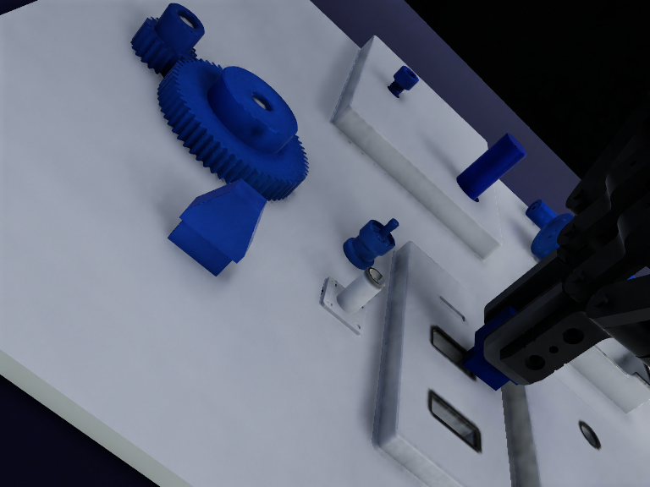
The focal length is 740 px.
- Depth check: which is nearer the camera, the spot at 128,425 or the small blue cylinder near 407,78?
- the spot at 128,425
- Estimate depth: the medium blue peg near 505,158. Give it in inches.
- 15.0 inches
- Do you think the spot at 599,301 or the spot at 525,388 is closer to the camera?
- the spot at 599,301
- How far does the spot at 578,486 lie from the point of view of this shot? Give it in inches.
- 10.5 inches
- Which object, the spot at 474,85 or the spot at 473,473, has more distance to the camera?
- the spot at 474,85
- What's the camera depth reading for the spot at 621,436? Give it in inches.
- 13.0 inches
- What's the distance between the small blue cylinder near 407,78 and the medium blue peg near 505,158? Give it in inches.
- 2.9 inches
